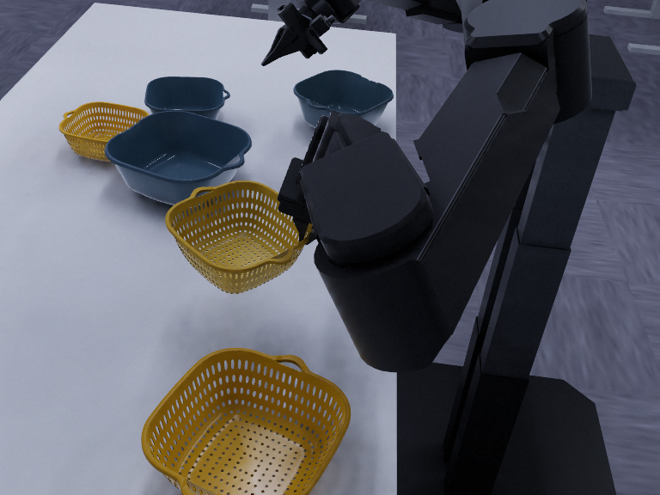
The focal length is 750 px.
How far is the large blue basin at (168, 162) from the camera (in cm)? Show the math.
Actual size: about 22.6 cm
Edge pixels: (122, 176), (239, 127)
Size in the image = sqrt((239 - 122)^2 + (176 - 127)^2) = 127 px
Distance from the camera = focal length * actual size / size in the image = 750 * 22.6 / 127 = 133.5 cm
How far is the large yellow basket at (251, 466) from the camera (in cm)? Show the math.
Actual size: about 22.0 cm
Edge pixels: (146, 421), (349, 421)
Size in the image = 349 - 146 = 203 px
Distance from the camera = focal length * actual size / size in the image = 750 * 22.0 / 203 = 81.3 cm
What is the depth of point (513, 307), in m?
1.151
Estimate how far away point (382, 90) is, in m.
1.539
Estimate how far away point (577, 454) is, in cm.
156.5
